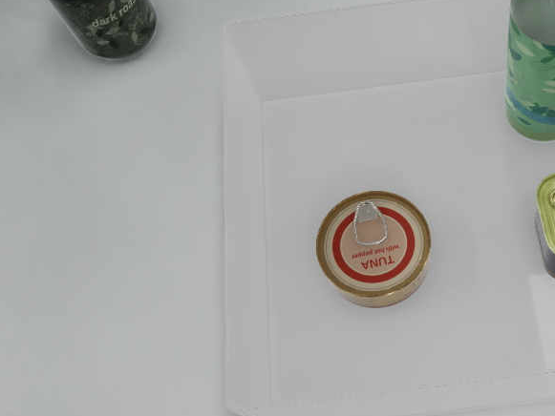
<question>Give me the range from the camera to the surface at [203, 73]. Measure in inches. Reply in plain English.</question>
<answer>Roughly 25.3 inches from the viewpoint.</answer>
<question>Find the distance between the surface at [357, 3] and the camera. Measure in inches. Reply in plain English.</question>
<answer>Around 25.3 inches.</answer>
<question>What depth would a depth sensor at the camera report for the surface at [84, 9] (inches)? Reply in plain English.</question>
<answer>23.8 inches from the camera.</answer>
